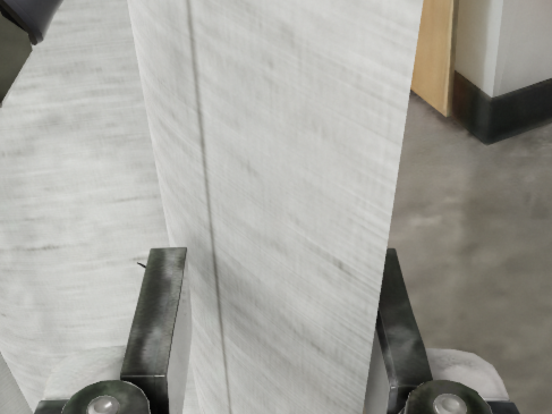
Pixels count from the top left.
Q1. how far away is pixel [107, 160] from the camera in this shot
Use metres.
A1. 0.221 metres

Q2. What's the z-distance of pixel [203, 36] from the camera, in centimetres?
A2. 10.5 centimetres

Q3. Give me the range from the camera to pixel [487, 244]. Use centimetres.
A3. 187.4 centimetres

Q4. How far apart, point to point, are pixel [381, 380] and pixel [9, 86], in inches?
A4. 3.0 inches

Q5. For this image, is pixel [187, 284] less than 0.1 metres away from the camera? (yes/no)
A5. no

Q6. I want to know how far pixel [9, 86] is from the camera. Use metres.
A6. 0.065 metres

